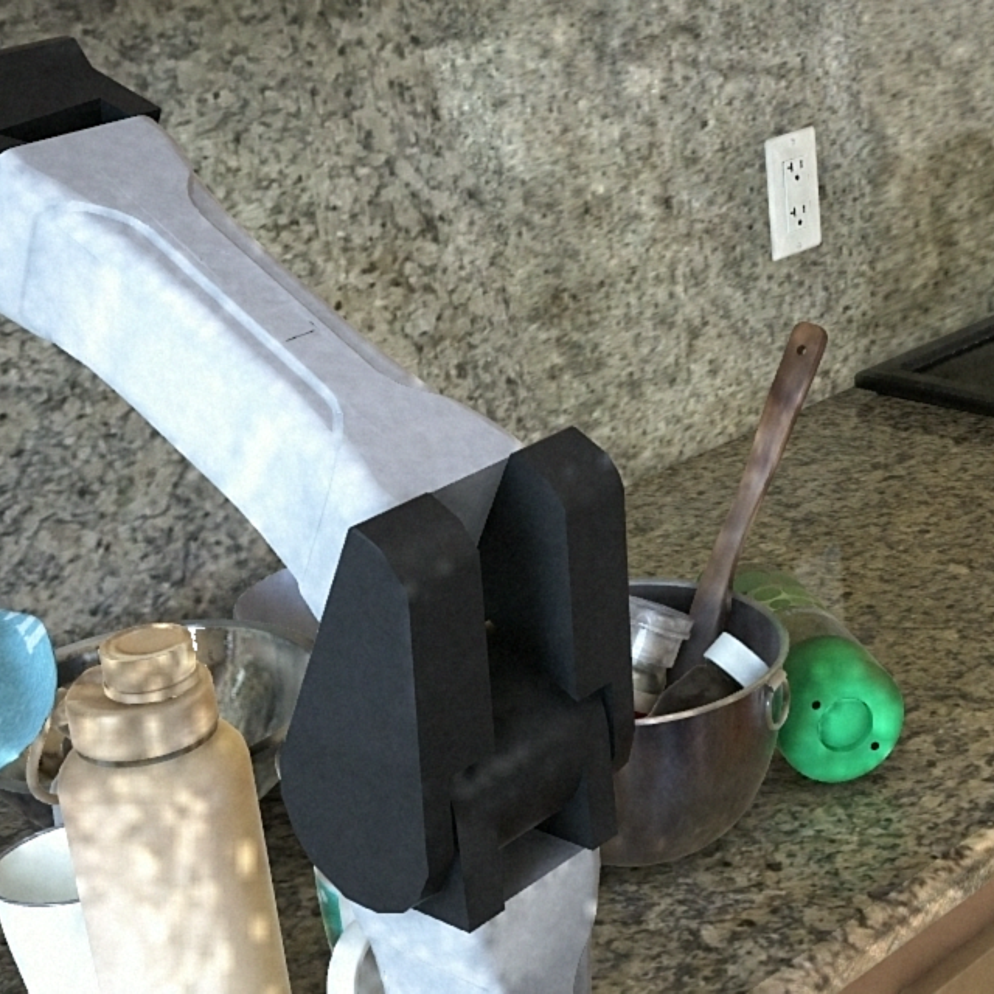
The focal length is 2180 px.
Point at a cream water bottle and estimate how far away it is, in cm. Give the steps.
Pixel: (202, 881)
Edge pixels: (77, 886), (266, 853)
Span in the image = sqrt((266 - 77)**2 + (886 - 853)**2) = 192 px
Physical span ~ 9.0 cm
Distance from the camera = focal length * physical span / span in the image = 2180 * 9.0 / 192 = 102.2 cm
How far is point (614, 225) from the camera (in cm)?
183.2
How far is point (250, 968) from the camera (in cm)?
106.5
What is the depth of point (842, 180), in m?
2.040
